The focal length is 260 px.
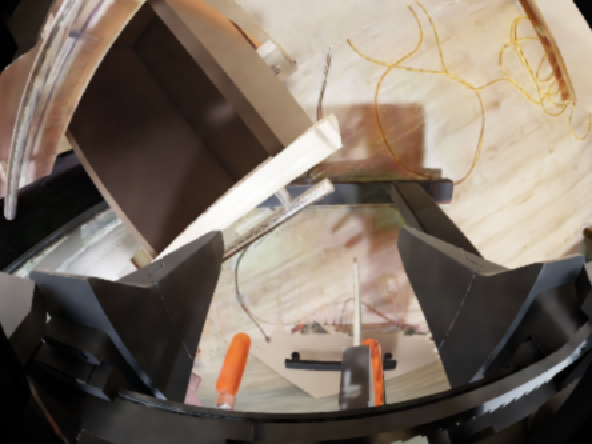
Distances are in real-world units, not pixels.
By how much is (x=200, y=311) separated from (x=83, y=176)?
283mm

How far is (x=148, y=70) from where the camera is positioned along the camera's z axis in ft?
1.201

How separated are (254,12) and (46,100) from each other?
0.236 meters

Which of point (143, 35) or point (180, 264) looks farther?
point (143, 35)

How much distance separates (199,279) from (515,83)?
108.1 cm

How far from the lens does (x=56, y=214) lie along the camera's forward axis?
0.185m

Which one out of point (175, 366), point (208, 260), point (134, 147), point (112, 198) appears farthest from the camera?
point (134, 147)

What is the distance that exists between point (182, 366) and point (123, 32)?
1.714ft

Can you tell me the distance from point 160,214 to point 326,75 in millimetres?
685

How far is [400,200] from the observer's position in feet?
2.087

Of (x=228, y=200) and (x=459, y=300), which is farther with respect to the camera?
(x=228, y=200)

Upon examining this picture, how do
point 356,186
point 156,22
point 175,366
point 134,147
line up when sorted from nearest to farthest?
point 175,366 < point 134,147 < point 156,22 < point 356,186

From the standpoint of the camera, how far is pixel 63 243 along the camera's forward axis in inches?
7.42

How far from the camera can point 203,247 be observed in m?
0.089

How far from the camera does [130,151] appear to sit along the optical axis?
0.261m

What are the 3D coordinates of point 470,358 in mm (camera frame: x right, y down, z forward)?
(54, 43, 59)

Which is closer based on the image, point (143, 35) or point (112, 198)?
point (112, 198)

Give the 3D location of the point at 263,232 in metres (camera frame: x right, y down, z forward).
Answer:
(-0.028, 0.009, 0.218)

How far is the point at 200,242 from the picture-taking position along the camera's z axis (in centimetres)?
9.3

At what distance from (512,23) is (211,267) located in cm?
115.1

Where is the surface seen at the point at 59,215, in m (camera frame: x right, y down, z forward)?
(-0.251, -0.007, 0.188)

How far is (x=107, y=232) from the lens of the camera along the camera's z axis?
0.248m

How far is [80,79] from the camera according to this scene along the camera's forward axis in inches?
4.97
